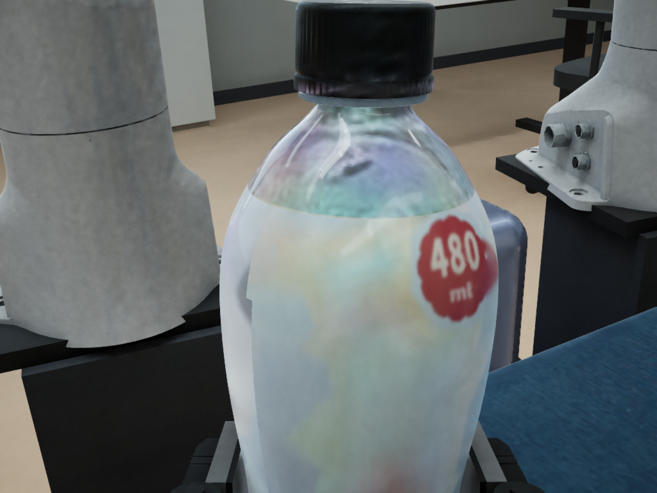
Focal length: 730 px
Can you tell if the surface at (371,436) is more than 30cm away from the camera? No.
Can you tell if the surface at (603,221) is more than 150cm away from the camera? No.
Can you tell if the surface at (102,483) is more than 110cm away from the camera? No.
